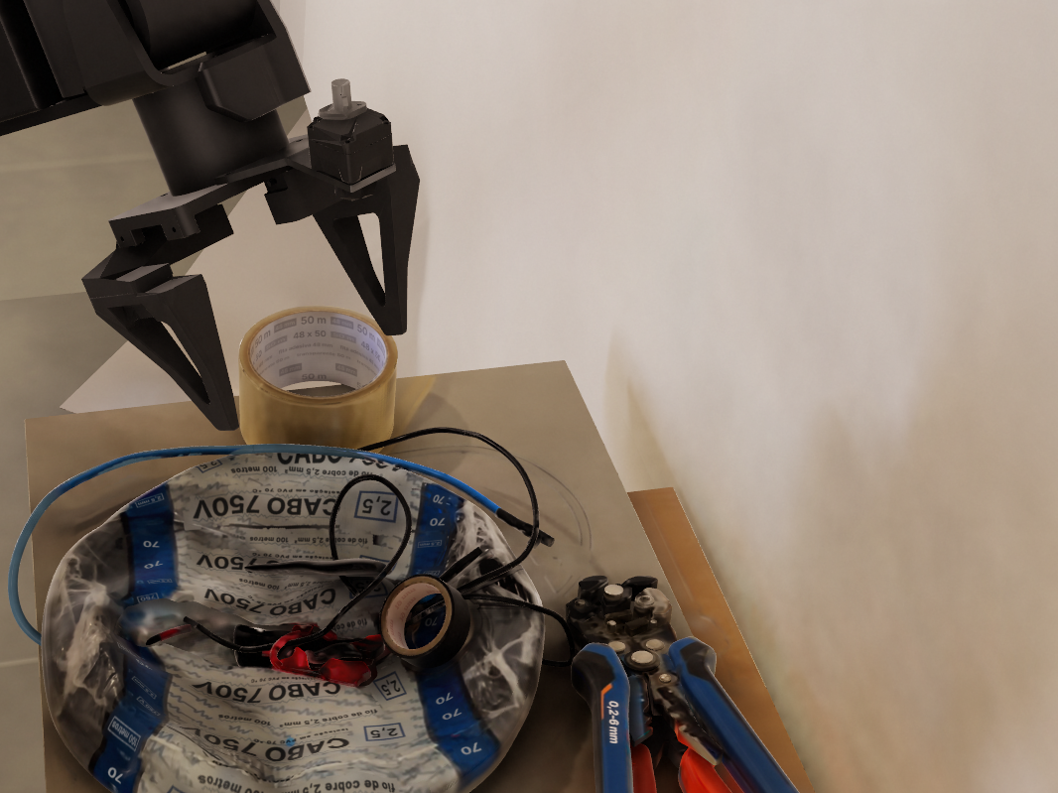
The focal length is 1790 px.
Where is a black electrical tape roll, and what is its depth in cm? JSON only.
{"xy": [391, 612], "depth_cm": 86.0}
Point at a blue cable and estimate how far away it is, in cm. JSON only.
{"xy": [24, 540], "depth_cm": 87.8}
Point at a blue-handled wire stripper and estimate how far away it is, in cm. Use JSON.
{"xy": [678, 670], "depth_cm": 84.3}
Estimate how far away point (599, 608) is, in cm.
89.6
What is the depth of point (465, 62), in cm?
143.3
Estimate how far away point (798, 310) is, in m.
0.81
